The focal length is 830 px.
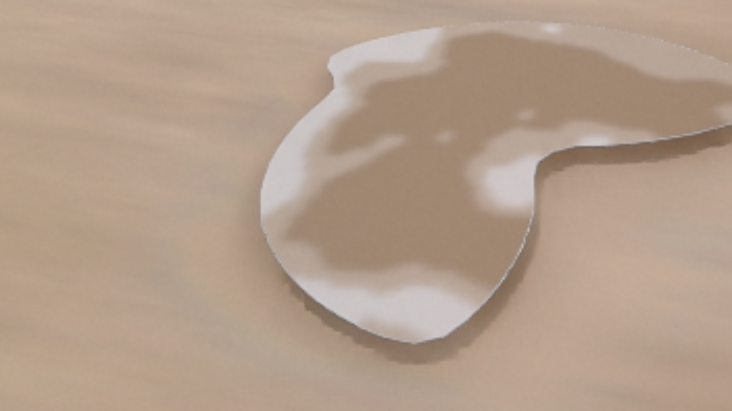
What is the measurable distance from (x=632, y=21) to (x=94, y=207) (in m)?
0.081

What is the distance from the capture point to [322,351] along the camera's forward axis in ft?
0.275

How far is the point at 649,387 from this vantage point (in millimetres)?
73

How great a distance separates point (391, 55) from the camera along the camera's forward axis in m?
0.124

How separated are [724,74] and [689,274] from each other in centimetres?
3.8

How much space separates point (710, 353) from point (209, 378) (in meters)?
0.048

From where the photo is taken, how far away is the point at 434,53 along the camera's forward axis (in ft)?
0.402

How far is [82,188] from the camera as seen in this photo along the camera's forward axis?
0.368 ft

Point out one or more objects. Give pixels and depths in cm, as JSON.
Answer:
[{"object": "brown sticker", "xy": [428, 222], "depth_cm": 9.3}]

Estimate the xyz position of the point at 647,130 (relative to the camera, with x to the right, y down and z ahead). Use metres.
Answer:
(0.035, -0.009, 0.100)

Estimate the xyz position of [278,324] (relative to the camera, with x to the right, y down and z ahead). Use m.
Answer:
(-0.009, 0.012, 0.088)

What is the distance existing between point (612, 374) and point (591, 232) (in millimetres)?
21

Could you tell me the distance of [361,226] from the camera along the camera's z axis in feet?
0.309

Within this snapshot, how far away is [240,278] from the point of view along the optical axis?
94 millimetres

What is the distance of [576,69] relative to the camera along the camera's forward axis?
0.373ft
